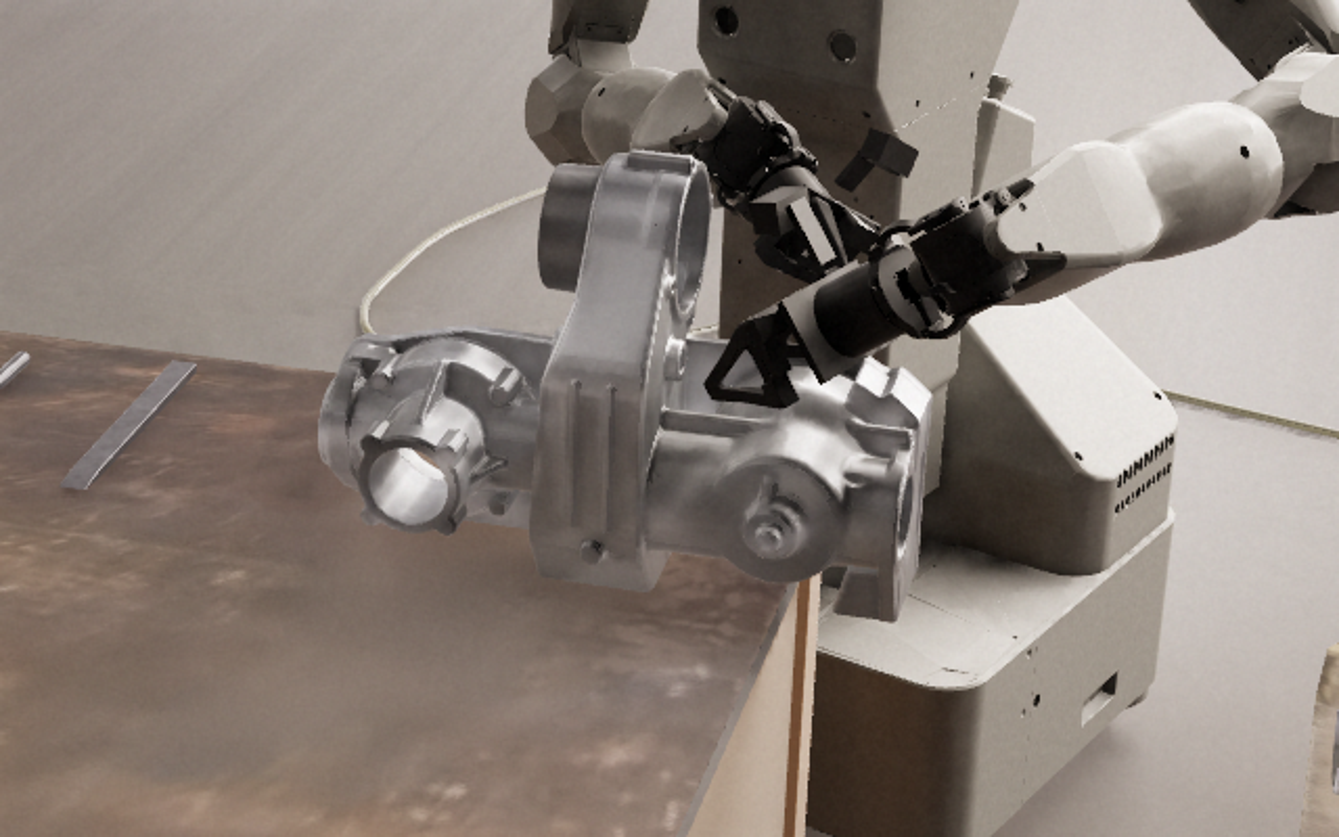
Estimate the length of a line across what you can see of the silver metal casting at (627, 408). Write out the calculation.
True size ≈ 33.6 cm
Edges: (606, 585), (660, 152)
Size in the image = √((660 − 606)² + (585 − 152)²) = 436 px
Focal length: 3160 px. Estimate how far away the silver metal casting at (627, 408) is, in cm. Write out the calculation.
Depth = focal length × true size ÷ size in the image = 3160 × 33.6 ÷ 436 = 243.5 cm
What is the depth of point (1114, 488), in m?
3.06
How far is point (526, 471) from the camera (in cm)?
245.3
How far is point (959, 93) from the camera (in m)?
2.89
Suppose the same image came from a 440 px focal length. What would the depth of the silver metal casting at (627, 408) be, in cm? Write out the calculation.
Depth = focal length × true size ÷ size in the image = 440 × 33.6 ÷ 436 = 33.9 cm
